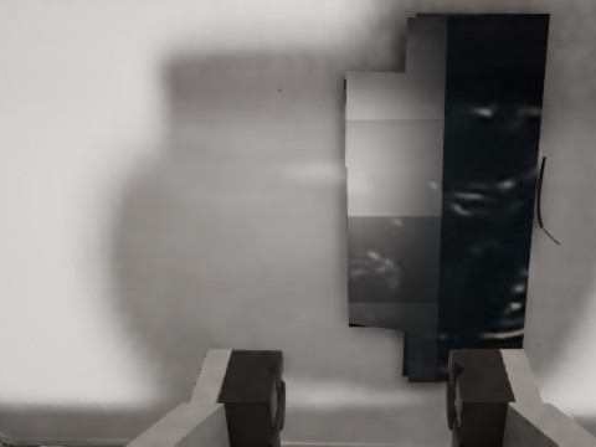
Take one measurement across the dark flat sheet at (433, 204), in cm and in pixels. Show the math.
Actual size ≈ 15.3 cm
Edge pixels: (419, 382), (450, 13)
Size in pixels = √((450 − 419)² + (382 − 13)²) = 370 px
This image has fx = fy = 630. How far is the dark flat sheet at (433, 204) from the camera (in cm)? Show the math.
Distance from the camera = focal length × actual size / size in pixels = 630 × 15.3 / 370 = 26.1 cm
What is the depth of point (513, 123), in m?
0.244
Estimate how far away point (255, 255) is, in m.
0.266
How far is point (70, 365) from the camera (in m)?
0.282
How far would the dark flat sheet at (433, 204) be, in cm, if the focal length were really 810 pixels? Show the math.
Distance from the camera = focal length × actual size / size in pixels = 810 × 15.3 / 370 = 33.5 cm
